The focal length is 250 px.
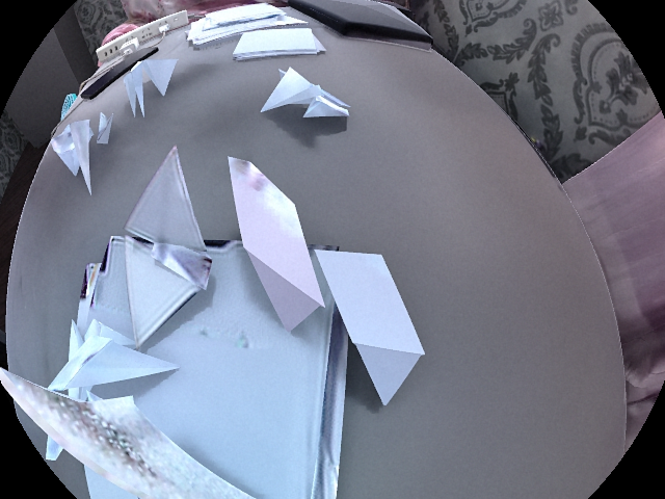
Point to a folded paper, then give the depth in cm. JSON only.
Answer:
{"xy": [173, 232], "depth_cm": 9.3}

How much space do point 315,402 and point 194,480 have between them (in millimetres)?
65

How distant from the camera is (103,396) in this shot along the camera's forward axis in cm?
7.7

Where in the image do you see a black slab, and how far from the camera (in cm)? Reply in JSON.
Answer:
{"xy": [353, 23], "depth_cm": 26.7}

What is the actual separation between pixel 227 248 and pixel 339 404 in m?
0.096

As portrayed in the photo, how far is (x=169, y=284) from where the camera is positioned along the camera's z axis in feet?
0.315

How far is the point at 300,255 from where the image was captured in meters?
0.095

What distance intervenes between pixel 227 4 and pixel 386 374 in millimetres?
753

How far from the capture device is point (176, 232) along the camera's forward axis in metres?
0.094

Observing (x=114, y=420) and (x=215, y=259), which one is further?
(x=215, y=259)

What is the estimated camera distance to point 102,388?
7.9cm

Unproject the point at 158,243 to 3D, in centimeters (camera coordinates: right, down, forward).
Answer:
(-8.0, -0.3, 9.3)

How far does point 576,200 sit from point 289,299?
1.248 ft

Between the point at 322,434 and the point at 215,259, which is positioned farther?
the point at 215,259

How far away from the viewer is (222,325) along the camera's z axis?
106mm

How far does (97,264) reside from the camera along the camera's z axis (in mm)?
107

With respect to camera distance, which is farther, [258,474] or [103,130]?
[103,130]

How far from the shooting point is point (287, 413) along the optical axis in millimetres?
94

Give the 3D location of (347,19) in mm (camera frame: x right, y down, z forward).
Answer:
(24, -370, 273)
